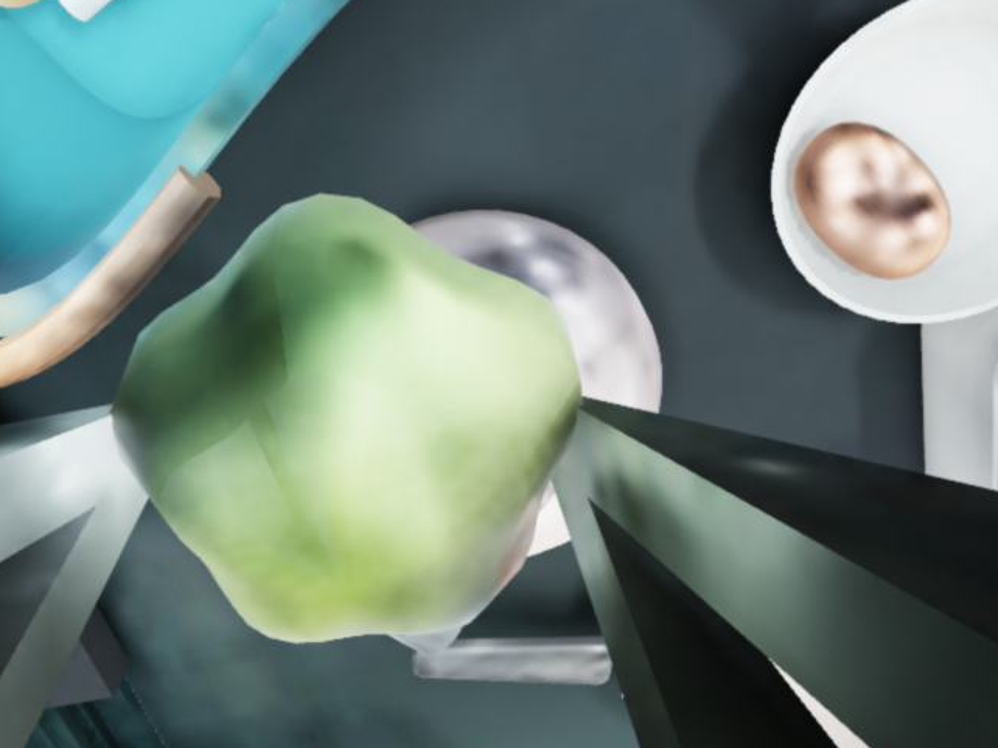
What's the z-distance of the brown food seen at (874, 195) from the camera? around 232 mm
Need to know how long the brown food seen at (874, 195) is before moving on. around 55 mm
